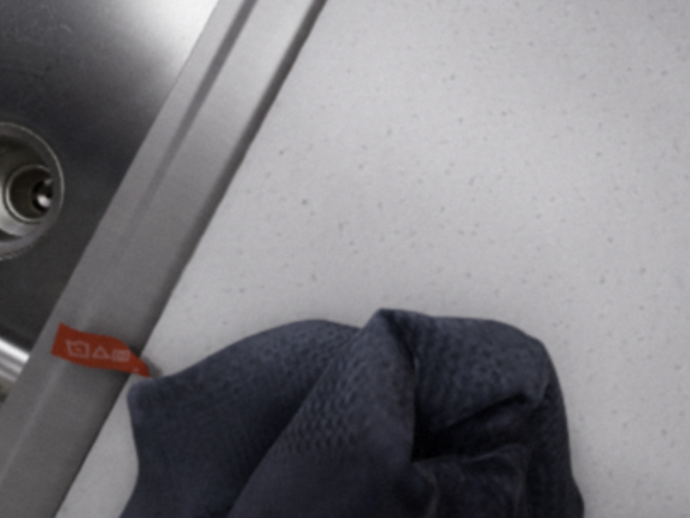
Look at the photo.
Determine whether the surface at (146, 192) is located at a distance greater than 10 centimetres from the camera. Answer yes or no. yes
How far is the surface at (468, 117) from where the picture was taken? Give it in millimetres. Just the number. 183
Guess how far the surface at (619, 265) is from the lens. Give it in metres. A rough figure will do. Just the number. 0.18
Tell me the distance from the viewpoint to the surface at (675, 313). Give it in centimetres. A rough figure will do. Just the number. 18
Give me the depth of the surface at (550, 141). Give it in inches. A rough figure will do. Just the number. 7
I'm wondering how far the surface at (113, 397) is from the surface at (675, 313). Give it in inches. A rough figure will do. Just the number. 11
